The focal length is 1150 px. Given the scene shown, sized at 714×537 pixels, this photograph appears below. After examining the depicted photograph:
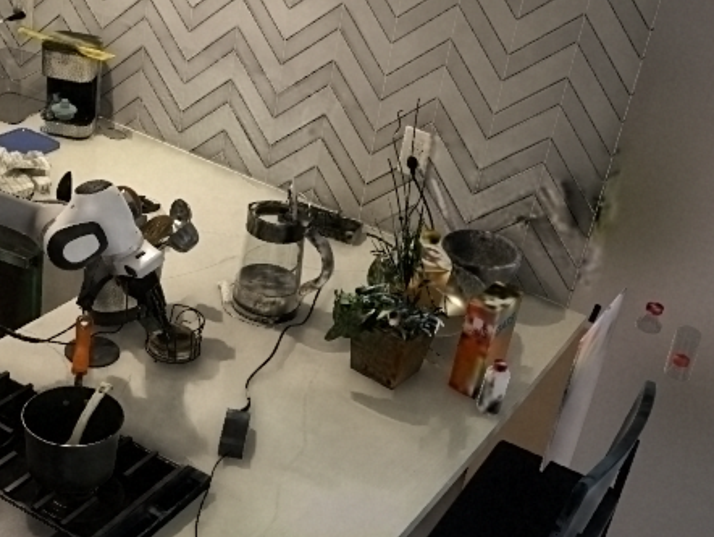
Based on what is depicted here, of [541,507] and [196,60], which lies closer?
[541,507]

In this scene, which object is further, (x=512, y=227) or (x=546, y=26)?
(x=512, y=227)

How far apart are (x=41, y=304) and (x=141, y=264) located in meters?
0.861

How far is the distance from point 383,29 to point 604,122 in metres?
0.593

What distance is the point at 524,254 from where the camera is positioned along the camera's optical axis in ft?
9.401

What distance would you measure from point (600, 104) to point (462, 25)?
37.6 cm

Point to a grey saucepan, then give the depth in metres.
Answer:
(46, 426), 2.002 metres

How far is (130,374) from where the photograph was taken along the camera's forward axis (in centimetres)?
230.4

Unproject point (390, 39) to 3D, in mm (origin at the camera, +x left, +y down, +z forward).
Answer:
(-81, -561, 2841)

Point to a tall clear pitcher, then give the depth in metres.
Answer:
(270, 225), 2.458 metres

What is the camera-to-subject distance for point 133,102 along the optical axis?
130.64 inches

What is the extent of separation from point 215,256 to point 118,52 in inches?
32.91

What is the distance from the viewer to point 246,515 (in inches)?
78.70

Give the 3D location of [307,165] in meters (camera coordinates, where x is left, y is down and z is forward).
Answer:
(0.133, -0.275, 3.094)

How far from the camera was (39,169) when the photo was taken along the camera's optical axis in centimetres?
296.6

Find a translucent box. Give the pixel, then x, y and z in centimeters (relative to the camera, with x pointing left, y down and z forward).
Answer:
[8, 96], at (97.4, -48.1, 320.8)

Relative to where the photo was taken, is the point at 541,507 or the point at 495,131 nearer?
the point at 541,507

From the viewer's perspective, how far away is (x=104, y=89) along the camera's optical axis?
132.11 inches

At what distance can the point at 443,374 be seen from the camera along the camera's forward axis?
2.500 meters

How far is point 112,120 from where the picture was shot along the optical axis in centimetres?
338.2
